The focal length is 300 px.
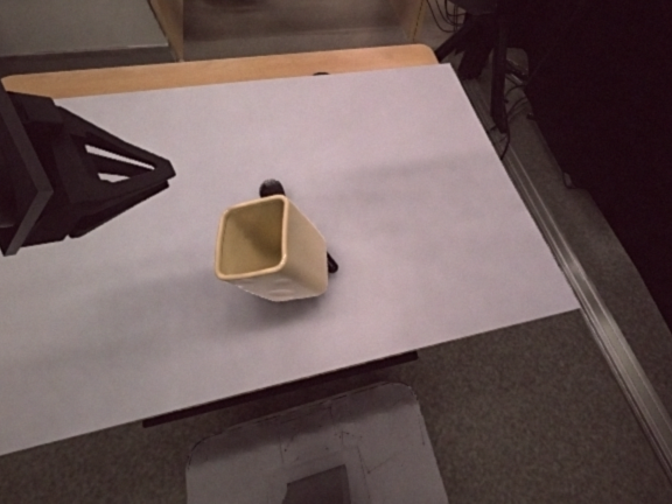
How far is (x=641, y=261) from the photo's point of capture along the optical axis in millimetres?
1018

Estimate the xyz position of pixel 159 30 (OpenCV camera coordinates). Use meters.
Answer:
(-0.745, -0.944, 1.342)

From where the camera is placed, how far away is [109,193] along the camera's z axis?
0.207 m

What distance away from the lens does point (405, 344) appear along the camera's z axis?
35.7 cm

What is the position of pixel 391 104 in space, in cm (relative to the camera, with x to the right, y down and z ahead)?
(10.1, -26.1, 52.1)

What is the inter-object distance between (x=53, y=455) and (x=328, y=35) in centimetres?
196.8

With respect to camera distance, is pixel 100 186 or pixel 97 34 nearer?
pixel 100 186

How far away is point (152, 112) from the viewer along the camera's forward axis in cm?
50.5

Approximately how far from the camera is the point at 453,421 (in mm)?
861

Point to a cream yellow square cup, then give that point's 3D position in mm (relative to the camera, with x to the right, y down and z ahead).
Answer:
(288, 249), at (-41, -2, 276)

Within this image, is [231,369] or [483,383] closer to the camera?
[231,369]

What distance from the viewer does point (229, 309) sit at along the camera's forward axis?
0.376 metres

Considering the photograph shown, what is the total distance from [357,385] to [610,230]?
1.177 meters

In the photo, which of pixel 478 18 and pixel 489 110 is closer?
pixel 478 18

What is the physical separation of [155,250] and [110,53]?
4.979 ft

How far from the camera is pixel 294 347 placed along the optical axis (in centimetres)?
35.8

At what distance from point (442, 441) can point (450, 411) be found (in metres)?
0.085

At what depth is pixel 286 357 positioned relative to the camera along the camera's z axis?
1.159 feet
